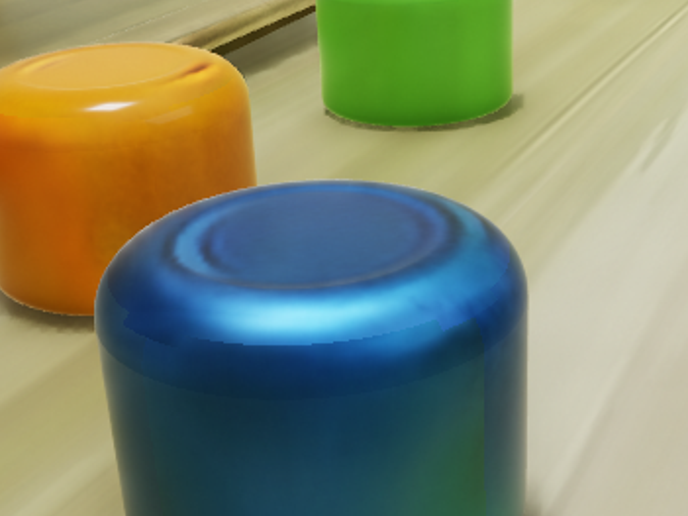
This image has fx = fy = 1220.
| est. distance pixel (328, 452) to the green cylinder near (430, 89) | 19.3 centimetres |
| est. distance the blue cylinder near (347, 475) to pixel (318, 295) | 1.9 centimetres |
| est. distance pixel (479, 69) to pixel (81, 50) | 11.1 centimetres |
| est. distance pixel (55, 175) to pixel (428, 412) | 10.2 centimetres |
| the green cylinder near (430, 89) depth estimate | 30.8 centimetres |
